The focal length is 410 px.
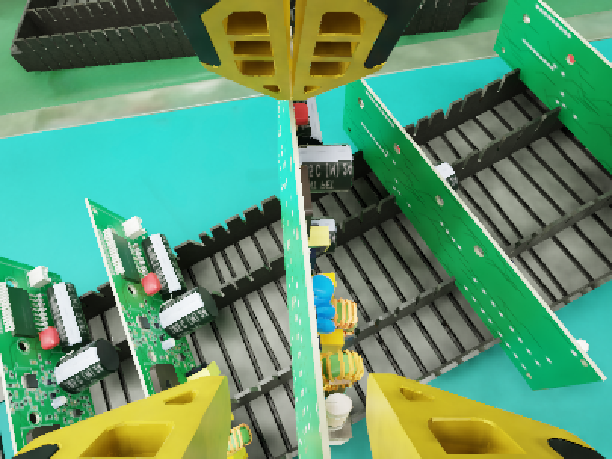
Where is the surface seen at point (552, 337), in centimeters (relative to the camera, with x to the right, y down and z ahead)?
(10.3, 4.5, 17.5)

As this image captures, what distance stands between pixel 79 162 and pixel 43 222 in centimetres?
5.8

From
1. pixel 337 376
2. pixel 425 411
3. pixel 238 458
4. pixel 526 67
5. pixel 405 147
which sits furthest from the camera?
pixel 526 67

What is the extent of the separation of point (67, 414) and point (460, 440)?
214mm

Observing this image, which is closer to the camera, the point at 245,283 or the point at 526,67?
the point at 245,283

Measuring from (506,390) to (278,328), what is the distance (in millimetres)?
137

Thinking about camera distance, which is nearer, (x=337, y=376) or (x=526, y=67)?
(x=337, y=376)

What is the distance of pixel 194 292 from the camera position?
221mm

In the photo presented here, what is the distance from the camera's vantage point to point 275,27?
3.94 inches

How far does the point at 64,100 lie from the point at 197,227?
0.684ft

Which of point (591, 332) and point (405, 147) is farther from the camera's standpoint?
point (591, 332)

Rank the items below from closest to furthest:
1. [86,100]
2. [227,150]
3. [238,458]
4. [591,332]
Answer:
[238,458] < [591,332] < [227,150] < [86,100]

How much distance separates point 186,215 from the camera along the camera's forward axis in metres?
0.30

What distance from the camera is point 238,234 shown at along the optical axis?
0.27 meters

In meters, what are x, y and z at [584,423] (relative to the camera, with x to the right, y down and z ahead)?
(0.151, 0.106, 0.227)

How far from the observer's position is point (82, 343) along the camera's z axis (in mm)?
227

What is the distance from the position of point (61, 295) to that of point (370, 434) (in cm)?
21.4

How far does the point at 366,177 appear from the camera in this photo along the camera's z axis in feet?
0.96

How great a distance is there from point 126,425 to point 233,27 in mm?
93

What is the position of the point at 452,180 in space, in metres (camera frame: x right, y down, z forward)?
(0.083, -0.028, 0.237)

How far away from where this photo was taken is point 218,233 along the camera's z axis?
0.26 metres

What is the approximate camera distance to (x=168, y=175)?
0.32 metres

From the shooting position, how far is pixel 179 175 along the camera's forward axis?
0.32m
